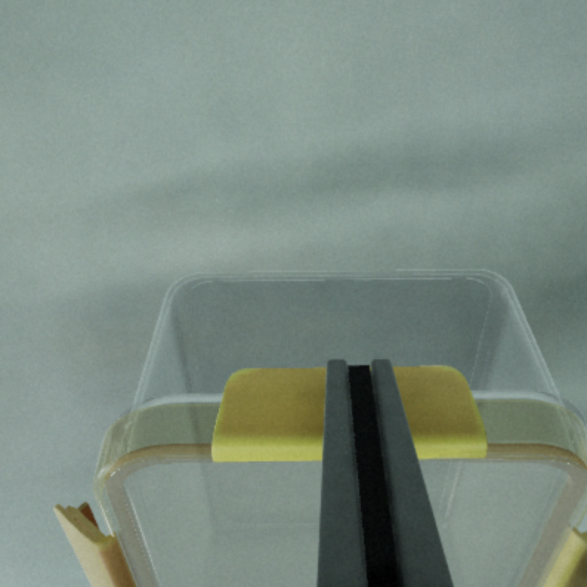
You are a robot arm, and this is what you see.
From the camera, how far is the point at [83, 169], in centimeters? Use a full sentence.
Relative to the camera, the point at [83, 169] sits at a depth of 20.8 cm.

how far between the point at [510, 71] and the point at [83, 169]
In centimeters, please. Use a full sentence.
The point at [83, 169] lies at a distance from the point at [510, 71] of about 12.3 cm.

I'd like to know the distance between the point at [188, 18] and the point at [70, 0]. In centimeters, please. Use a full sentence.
Going straight from the point at [188, 18] to the point at [70, 0] covers 2.9 cm.

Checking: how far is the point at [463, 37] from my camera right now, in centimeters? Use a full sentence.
Looking through the camera, the point at [463, 37] is about 18.0 cm away.

